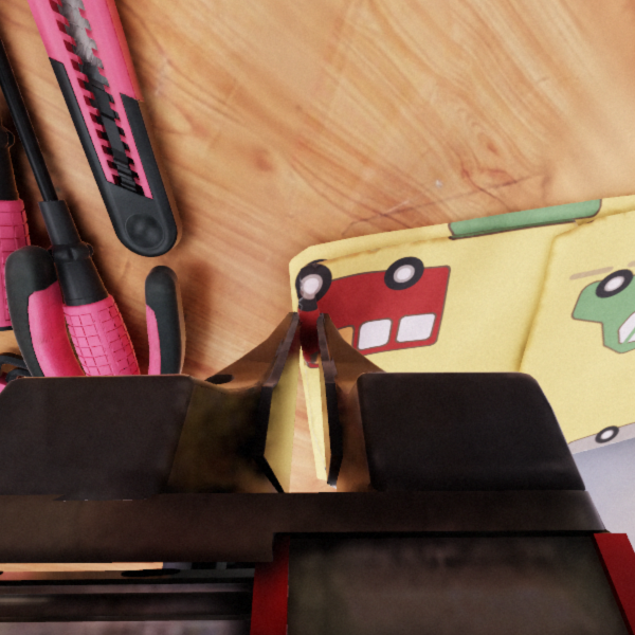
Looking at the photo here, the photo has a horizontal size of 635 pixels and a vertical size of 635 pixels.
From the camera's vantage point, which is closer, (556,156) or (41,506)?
(41,506)

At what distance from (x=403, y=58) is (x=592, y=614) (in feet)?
0.55

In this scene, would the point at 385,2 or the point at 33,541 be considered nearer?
the point at 33,541

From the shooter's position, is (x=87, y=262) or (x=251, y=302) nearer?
(x=87, y=262)

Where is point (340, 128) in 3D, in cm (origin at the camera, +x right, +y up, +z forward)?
(1.0, 8.1, 14.1)

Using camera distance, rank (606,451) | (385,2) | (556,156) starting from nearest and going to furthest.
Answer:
(385,2), (556,156), (606,451)

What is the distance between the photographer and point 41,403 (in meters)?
0.03

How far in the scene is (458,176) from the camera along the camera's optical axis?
0.514ft

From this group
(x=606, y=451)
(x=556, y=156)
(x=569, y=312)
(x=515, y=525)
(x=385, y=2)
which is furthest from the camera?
(x=606, y=451)

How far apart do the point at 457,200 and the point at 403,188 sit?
29 mm

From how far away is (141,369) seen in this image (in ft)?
0.58

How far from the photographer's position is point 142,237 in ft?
0.45

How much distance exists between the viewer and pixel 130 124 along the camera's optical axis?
0.12 meters

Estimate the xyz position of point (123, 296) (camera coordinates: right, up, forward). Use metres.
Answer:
(-0.095, 0.010, 0.159)

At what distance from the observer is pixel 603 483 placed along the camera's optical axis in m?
0.25

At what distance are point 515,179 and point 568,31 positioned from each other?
5.7 cm

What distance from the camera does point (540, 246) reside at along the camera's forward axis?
6.68 inches

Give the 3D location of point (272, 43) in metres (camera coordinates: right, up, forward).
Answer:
(-0.017, 0.104, 0.126)

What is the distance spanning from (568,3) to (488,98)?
42 millimetres

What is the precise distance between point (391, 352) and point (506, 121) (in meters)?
0.12

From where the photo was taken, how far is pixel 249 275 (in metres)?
0.16

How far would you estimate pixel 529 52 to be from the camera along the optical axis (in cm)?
13.9

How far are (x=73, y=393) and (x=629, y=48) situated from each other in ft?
0.76
